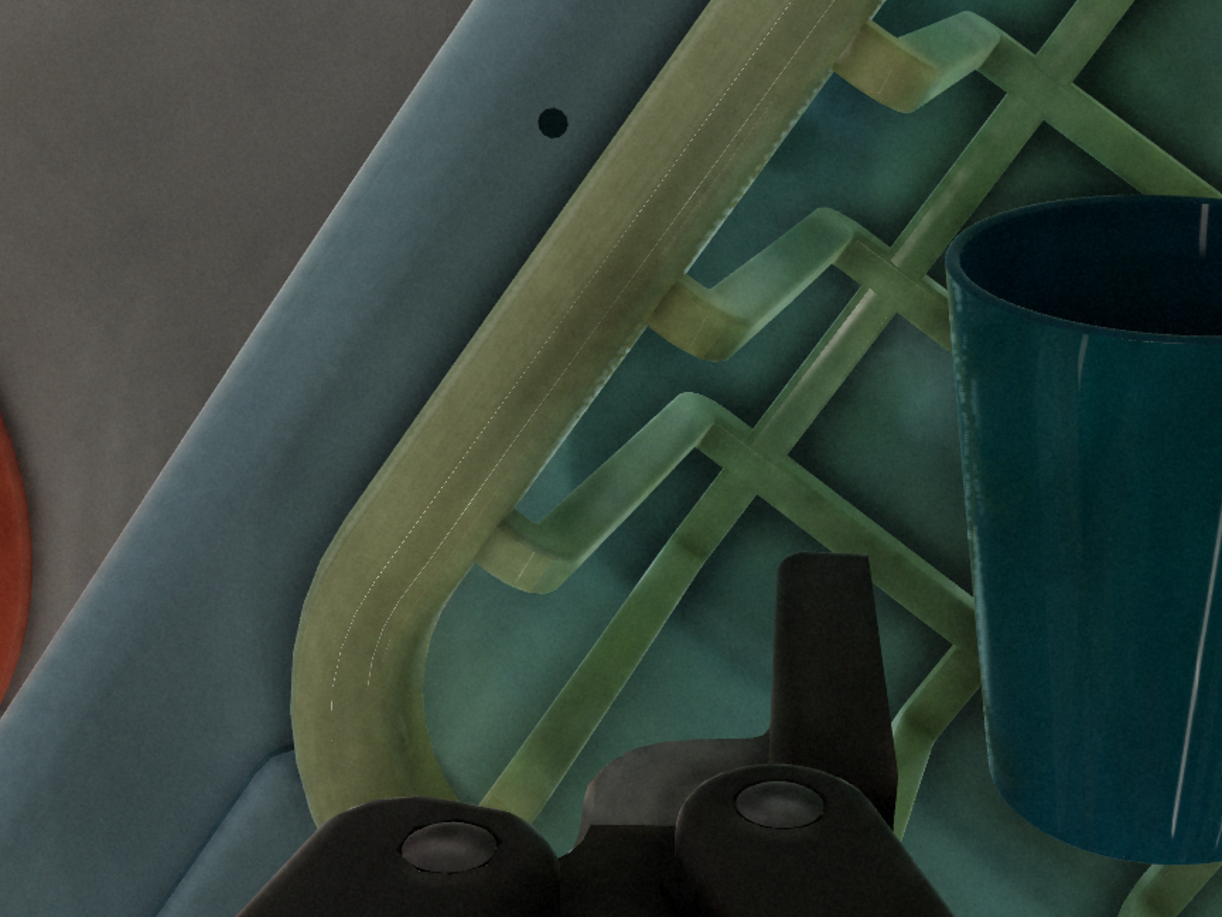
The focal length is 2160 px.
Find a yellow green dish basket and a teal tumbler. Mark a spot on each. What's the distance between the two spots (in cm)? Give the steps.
Yellow green dish basket: at (679, 171), depth ≈ 16.1 cm
Teal tumbler: at (1188, 576), depth ≈ 18.4 cm
Offset across the image ≈ 5.5 cm
Depth offset = 18.4 − 16.1 = 2.3 cm
Straight-line distance = √(offset across the image² + depth offset²) = √(5.5² + 2.3²) = 6.0 cm
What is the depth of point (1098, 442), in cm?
18.1
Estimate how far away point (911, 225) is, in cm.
21.9
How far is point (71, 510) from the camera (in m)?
0.299
